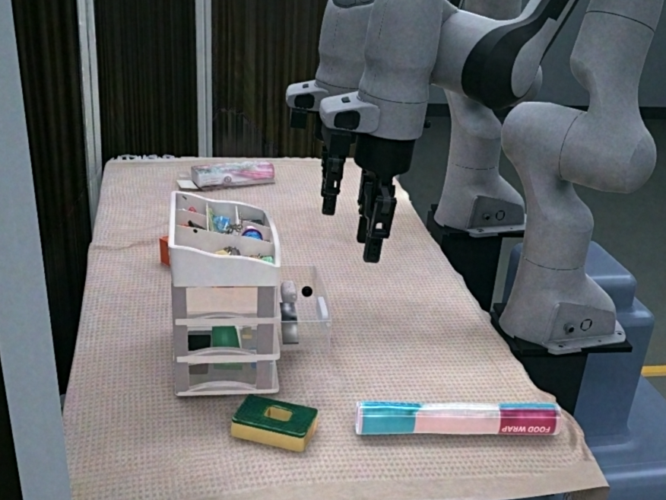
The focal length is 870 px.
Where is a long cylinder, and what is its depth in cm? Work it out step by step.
Location: (378, 415)
Opposite edges: (355, 417), (561, 417)
Size in pixels = 561 - 355 = 206 px
Real size ≈ 30.0 cm
Distance from the camera = focal length * real size / size in pixels = 870 * 30.0 / 206 = 126.7 cm
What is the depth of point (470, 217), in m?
1.899
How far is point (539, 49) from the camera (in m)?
1.059
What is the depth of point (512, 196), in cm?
192.2
